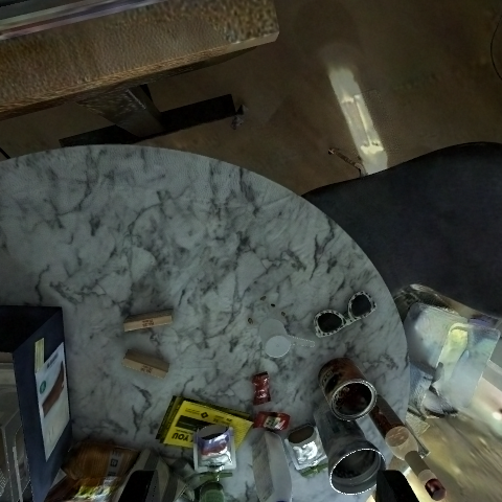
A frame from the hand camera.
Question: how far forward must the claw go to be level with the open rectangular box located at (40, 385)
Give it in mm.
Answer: 280 millimeters

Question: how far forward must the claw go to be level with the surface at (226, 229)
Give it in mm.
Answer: 364 millimeters

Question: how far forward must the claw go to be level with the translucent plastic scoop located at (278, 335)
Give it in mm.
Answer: 349 millimeters

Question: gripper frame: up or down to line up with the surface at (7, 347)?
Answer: down

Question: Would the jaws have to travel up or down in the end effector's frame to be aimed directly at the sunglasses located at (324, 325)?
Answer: down

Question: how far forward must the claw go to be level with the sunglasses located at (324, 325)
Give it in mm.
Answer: 393 millimeters

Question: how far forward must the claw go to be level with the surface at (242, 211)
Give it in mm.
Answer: 364 millimeters

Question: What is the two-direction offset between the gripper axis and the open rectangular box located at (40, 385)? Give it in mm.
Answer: left: 298 millimeters / down: 151 millimeters

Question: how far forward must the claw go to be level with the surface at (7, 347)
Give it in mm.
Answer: 238 millimeters

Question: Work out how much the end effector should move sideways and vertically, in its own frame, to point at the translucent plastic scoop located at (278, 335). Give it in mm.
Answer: right: 39 millimeters / down: 108 millimeters

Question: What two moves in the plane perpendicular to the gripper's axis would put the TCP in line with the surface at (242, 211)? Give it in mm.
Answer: left: 20 millimeters / up: 89 millimeters

